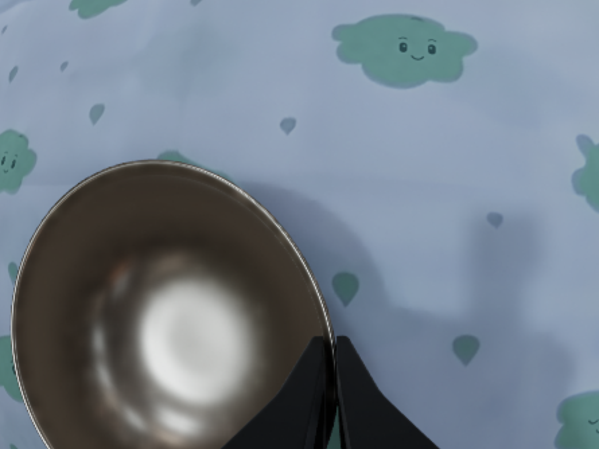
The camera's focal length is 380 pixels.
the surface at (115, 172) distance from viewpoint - 5 in
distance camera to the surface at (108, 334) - 6 in
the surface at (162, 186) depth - 5 in
